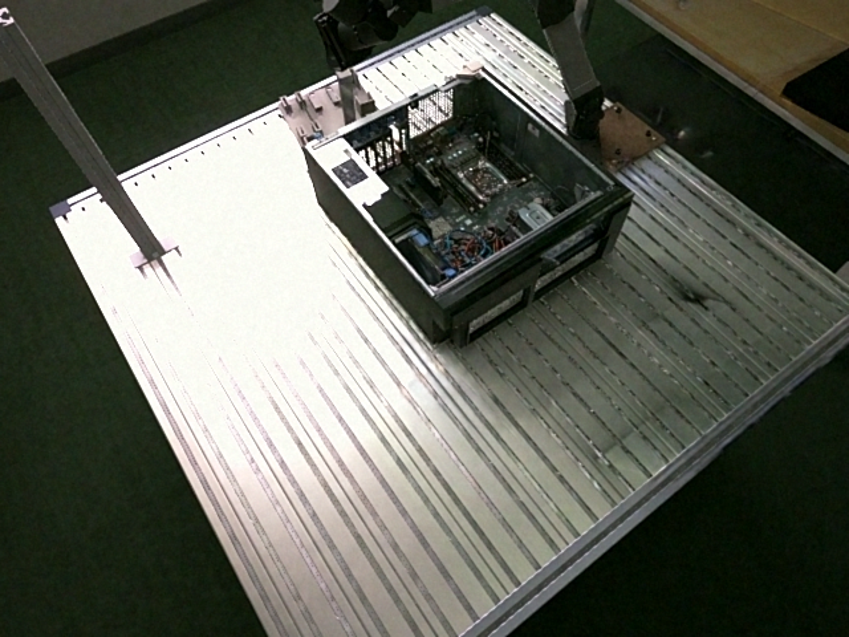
### how wide is the open computer case @ x=541, y=182, more than 0.19 m? Format: JSON
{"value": true}

### what is distance of the open computer case @ x=541, y=182 to the camera
Answer in m. Format: JSON
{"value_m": 1.26}

